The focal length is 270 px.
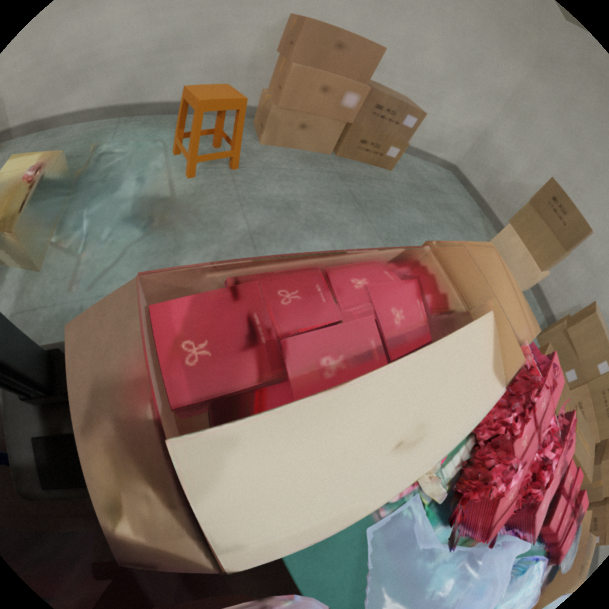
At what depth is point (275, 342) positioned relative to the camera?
1.200 ft

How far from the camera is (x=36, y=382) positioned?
0.39m

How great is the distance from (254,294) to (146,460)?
0.27m

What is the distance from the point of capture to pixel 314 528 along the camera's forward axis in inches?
8.93

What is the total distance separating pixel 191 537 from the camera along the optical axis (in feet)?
0.64

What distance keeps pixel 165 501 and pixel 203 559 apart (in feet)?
0.26

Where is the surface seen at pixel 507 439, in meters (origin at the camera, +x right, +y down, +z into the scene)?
(0.489, 0.326, 0.468)

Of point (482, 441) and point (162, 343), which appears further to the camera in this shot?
point (482, 441)

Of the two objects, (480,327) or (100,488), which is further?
(480,327)

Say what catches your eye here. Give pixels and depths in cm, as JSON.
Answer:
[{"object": "open cardboard box", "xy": [305, 478], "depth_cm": 23.3}]

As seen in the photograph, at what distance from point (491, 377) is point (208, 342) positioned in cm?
48.7

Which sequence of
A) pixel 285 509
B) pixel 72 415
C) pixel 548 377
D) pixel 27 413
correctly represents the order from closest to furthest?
pixel 285 509
pixel 72 415
pixel 27 413
pixel 548 377

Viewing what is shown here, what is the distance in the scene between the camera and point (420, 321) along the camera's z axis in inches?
18.89

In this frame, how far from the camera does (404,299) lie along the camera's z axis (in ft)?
1.62

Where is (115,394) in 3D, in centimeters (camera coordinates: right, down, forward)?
(-22.9, 10.8, 26.2)

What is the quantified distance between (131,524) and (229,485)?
6.79 inches

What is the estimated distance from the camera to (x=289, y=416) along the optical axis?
23.9 centimetres

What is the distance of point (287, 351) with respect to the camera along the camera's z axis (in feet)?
1.12
